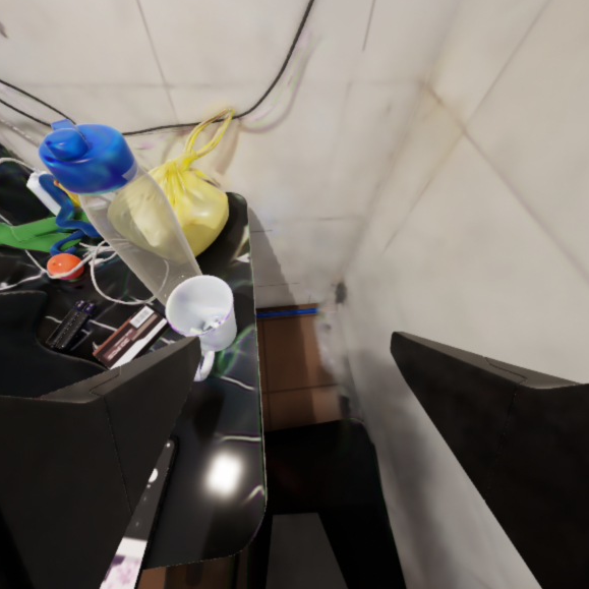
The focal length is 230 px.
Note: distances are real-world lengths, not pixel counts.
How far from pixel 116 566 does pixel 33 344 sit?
31.0 cm

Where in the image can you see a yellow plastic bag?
(177,179)

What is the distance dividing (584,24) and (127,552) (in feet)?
2.188

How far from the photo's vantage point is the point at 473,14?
0.310 m

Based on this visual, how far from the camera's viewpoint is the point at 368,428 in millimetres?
857

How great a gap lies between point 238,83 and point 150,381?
473 millimetres

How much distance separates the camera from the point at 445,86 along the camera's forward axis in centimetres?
36.7

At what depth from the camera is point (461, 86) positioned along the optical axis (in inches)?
13.38

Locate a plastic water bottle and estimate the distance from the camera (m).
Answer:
(151, 221), 0.227 m

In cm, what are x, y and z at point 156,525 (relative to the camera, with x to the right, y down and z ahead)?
(-15.4, 25.5, 25.9)

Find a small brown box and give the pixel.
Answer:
(138, 330)

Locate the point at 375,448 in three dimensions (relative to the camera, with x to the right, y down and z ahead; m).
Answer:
(0.268, 0.511, 0.811)

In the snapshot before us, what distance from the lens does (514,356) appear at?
316 mm

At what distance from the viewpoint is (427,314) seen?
1.547 ft

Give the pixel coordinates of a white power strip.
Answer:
(35,178)

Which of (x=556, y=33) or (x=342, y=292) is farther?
(x=342, y=292)

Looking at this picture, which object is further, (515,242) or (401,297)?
(401,297)

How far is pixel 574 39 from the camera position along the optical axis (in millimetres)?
222

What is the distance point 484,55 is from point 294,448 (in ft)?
3.376

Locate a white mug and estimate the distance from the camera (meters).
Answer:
(207, 304), 0.348 meters

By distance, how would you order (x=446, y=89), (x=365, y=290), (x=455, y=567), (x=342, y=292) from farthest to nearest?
(x=342, y=292)
(x=365, y=290)
(x=455, y=567)
(x=446, y=89)

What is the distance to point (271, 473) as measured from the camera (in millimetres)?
800

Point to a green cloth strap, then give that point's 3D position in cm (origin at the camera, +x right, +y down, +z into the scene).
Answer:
(40, 230), at (-48.3, -12.2, 41.6)
